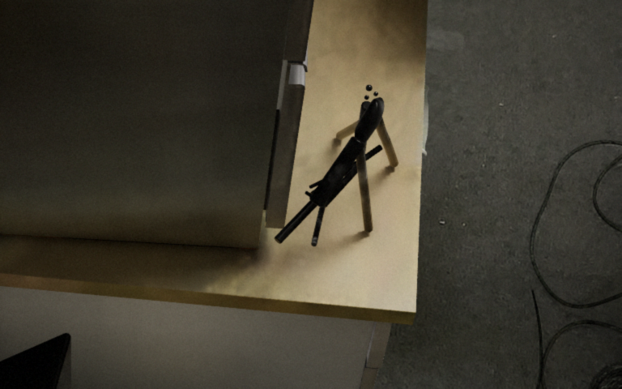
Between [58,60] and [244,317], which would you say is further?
[244,317]

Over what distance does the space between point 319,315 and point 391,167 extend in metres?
0.198

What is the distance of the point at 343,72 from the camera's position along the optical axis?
8.068 feet

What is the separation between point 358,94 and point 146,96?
0.423 meters

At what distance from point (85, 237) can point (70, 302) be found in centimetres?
8.8

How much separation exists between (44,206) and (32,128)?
5.79 inches

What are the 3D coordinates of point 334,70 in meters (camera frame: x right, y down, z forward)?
(0.028, -0.143, 2.459)

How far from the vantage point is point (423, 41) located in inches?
98.11

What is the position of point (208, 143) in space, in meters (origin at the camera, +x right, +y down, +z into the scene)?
(-0.103, -0.051, 2.149)

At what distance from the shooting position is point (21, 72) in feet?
6.725

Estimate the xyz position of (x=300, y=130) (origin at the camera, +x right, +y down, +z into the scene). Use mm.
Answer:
(-12, -72, 2411)

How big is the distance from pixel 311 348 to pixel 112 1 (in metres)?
0.602

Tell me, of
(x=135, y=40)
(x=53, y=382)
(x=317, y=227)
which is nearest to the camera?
(x=53, y=382)

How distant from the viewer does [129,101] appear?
208.8 cm

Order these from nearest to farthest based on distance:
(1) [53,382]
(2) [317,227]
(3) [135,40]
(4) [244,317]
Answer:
1. (1) [53,382]
2. (3) [135,40]
3. (2) [317,227]
4. (4) [244,317]

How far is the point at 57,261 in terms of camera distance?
2.295 metres

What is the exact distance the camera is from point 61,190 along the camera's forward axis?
2227mm

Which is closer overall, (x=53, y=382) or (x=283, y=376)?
(x=53, y=382)

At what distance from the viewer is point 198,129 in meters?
2.127

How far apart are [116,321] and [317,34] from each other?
0.411 metres

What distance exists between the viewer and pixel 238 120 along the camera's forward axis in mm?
2113

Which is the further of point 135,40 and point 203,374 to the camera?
point 203,374

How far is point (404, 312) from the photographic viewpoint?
229.9cm
